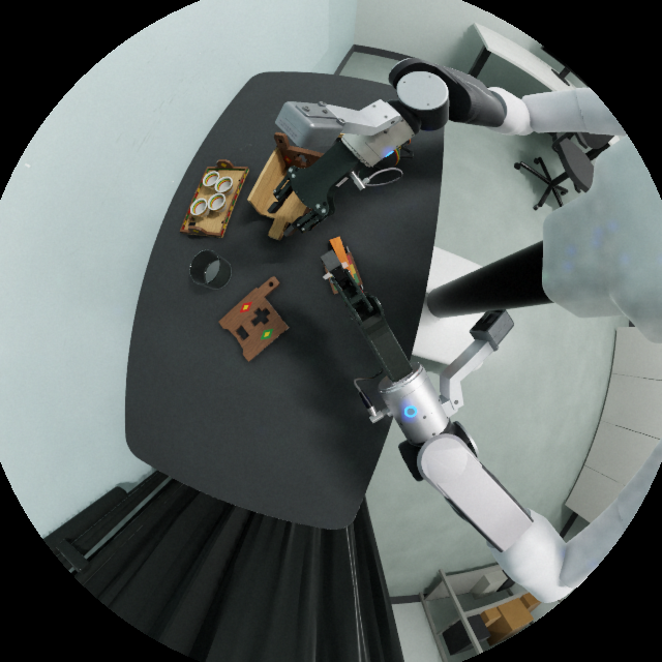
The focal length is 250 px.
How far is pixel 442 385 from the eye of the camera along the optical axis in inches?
10.38

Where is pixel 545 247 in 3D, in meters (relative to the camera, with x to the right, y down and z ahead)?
(0.372, -0.144, 0.292)

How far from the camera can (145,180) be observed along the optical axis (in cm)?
34.6

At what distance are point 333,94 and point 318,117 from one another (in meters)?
0.56

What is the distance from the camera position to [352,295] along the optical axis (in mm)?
233

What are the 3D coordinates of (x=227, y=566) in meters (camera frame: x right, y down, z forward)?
(-0.302, 0.683, 0.429)

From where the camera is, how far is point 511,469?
1.19 metres

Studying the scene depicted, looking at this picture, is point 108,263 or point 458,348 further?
point 458,348

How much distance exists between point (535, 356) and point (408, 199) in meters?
1.46

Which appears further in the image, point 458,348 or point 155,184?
point 458,348

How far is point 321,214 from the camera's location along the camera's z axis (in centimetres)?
29.6

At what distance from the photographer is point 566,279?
0.24m

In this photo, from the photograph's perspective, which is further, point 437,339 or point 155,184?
point 437,339

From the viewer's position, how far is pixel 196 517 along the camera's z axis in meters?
0.50

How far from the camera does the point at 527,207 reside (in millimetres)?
1208

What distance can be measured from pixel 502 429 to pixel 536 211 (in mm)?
1571

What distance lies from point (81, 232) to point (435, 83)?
0.56m
